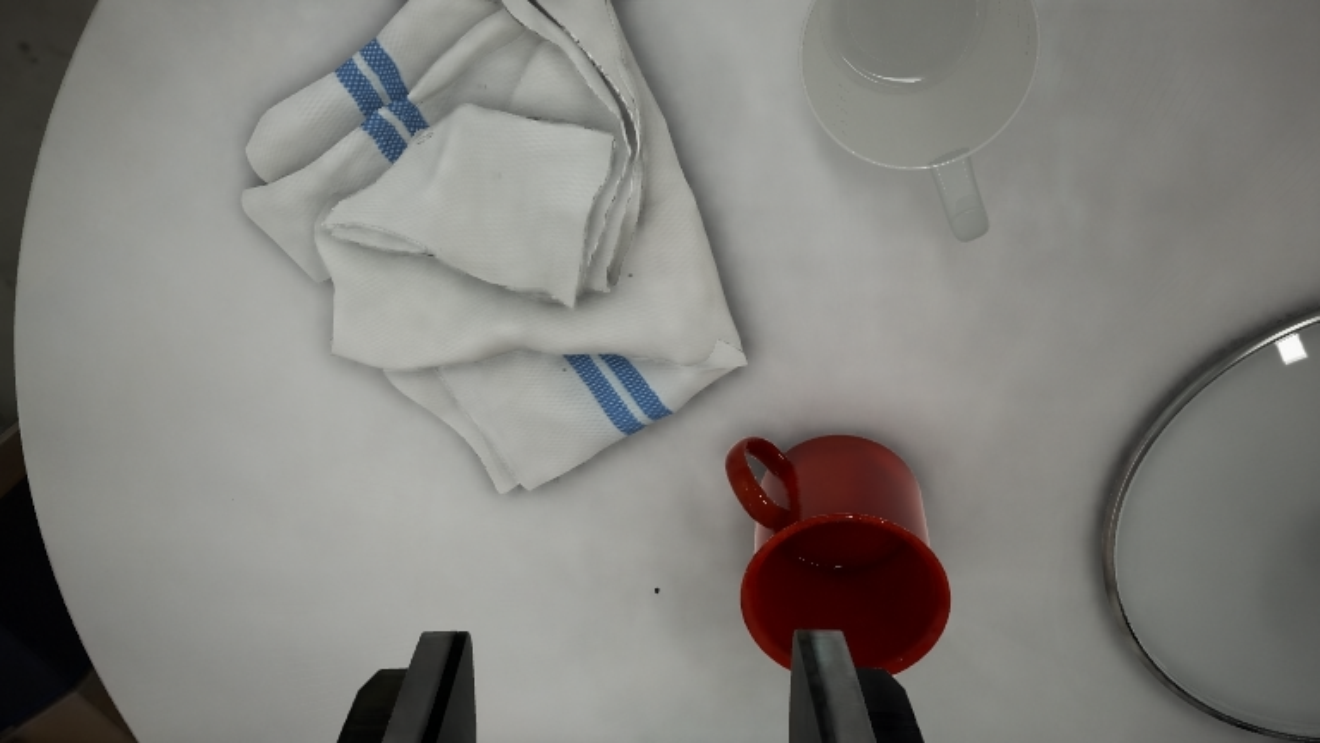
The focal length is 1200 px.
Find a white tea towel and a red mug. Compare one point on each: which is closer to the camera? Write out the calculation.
White tea towel: at (501, 246), depth ≈ 51.4 cm
Red mug: at (884, 563), depth ≈ 59.5 cm
Depths: 51.4 < 59.5
Closer to the camera: white tea towel
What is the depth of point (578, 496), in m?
0.605
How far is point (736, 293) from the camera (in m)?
0.547
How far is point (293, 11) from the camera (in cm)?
51.2
